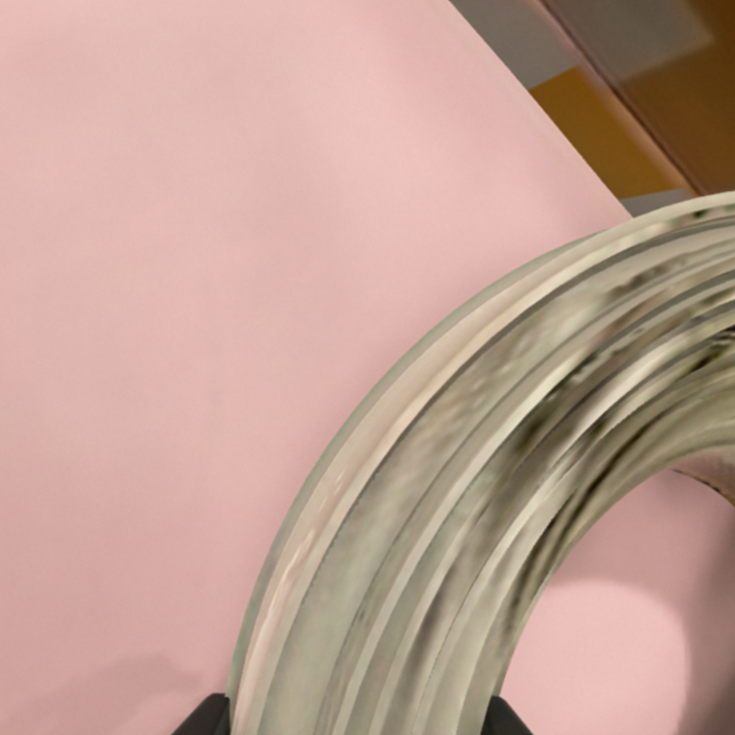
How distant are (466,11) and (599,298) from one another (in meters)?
0.208

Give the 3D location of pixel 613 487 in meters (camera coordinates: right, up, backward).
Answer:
(0.030, -0.015, -0.096)

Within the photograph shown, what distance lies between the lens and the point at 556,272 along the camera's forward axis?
0.285 feet

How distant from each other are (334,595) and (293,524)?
20 mm

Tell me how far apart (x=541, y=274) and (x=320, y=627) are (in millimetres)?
45

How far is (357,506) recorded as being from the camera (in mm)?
82

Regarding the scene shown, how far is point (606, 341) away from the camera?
0.267ft

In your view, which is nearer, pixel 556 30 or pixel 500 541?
pixel 500 541

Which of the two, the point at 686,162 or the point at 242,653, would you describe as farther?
the point at 686,162

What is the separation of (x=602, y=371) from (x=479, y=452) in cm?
1.6

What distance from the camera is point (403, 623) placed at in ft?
0.251

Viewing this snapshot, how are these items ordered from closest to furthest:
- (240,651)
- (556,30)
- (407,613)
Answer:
(407,613)
(240,651)
(556,30)

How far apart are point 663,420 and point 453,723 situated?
44 millimetres

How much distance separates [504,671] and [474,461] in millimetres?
41

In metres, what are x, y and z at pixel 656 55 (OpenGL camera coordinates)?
(0.080, 0.086, -0.216)

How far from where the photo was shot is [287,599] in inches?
3.13

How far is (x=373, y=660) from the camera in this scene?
7.8 cm

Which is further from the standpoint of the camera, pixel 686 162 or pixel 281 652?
pixel 686 162

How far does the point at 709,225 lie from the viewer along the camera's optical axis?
9.6cm

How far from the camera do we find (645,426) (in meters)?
0.096

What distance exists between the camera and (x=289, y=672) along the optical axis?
3.17 inches

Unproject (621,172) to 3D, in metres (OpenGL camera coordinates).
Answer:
(0.090, 0.069, -0.277)

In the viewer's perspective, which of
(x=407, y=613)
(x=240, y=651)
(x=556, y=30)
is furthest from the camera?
(x=556, y=30)
